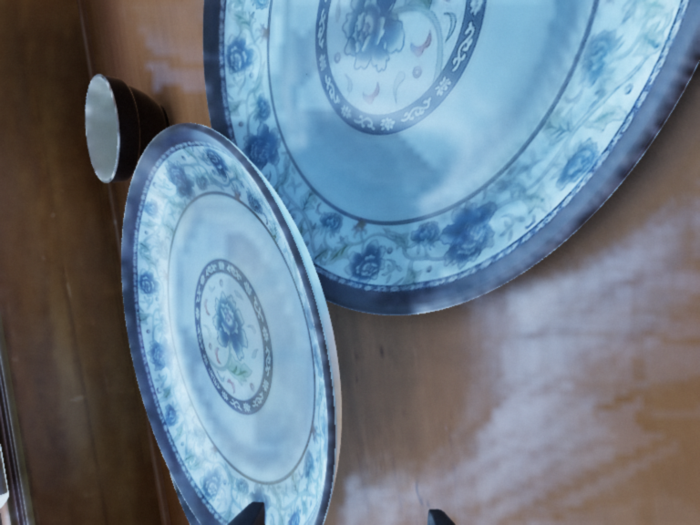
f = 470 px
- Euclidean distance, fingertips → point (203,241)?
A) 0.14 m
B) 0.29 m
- A) 0.14 m
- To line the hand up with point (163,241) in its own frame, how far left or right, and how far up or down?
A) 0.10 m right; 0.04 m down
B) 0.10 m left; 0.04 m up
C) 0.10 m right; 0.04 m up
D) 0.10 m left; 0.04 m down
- B) 0.10 m left; 0.04 m up
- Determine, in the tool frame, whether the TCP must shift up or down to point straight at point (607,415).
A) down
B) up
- B) up
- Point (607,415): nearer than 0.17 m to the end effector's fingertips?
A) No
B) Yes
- B) Yes
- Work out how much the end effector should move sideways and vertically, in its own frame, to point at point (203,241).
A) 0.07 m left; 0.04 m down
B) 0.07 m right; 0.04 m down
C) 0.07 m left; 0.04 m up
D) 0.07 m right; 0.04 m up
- C) 0.07 m left; 0.04 m up
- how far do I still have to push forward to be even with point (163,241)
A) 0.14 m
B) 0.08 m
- A) 0.14 m
